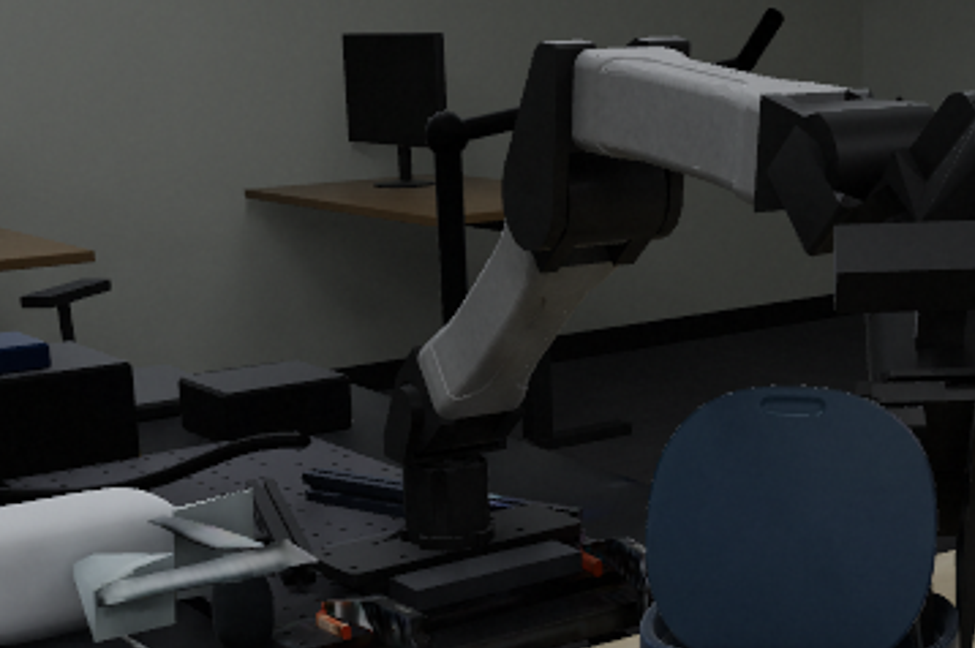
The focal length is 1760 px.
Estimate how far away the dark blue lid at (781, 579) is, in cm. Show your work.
Physical size ≈ 11.1 cm
Opposite edges: (648, 579), (930, 579)
Size in the image = 930 - 648 = 282 px
Depth = focal length * physical size / size in the image = 1760 * 11.1 / 282 = 69.3 cm
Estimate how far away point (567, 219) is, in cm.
101.1
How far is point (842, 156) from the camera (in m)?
0.793
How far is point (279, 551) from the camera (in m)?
1.146
